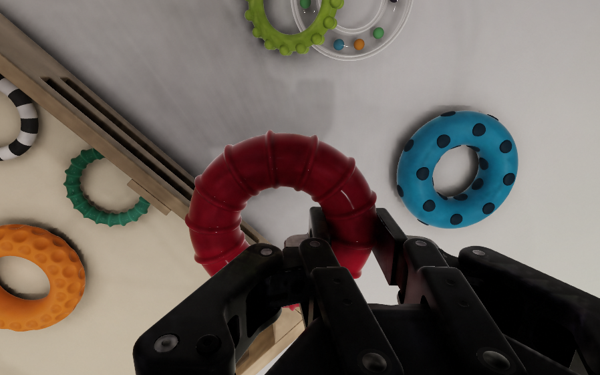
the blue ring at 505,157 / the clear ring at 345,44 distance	15 cm
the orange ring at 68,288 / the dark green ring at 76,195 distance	7 cm
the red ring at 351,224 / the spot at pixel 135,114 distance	18 cm
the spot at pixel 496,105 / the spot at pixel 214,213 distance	25 cm
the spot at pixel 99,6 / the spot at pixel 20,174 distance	13 cm
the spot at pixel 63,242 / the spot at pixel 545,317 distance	29 cm
